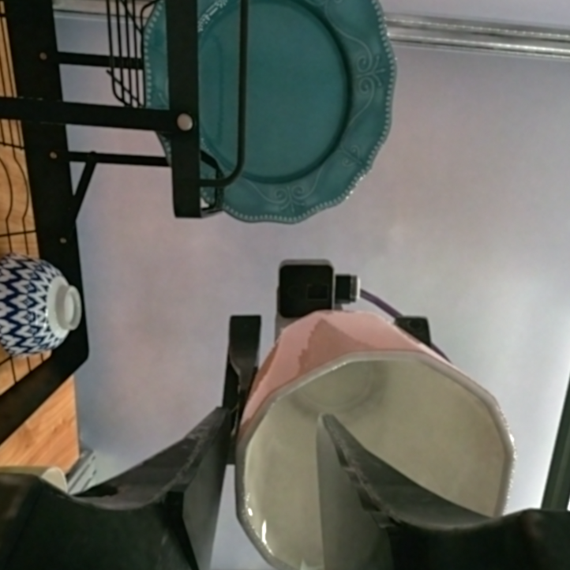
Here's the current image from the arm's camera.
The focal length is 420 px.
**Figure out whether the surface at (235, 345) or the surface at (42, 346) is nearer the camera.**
the surface at (235, 345)

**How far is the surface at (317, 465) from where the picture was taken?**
13.3 cm

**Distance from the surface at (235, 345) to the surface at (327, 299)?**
8.8 cm

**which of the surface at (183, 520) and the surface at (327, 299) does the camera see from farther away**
the surface at (327, 299)

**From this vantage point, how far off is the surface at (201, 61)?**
38.1 cm

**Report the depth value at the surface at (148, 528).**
5.9 cm

